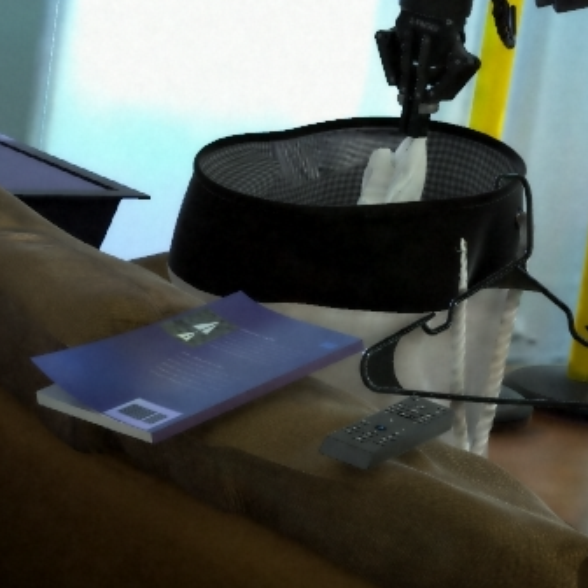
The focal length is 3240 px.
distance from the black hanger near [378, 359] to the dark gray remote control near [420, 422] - 0.5 m
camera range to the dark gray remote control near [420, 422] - 2.6 m
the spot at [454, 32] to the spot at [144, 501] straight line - 0.7 m
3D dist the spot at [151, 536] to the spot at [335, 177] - 0.8 m
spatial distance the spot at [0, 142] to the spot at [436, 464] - 1.3 m
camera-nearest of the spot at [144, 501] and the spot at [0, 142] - the spot at [144, 501]
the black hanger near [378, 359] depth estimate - 3.1 m
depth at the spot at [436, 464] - 2.6 m
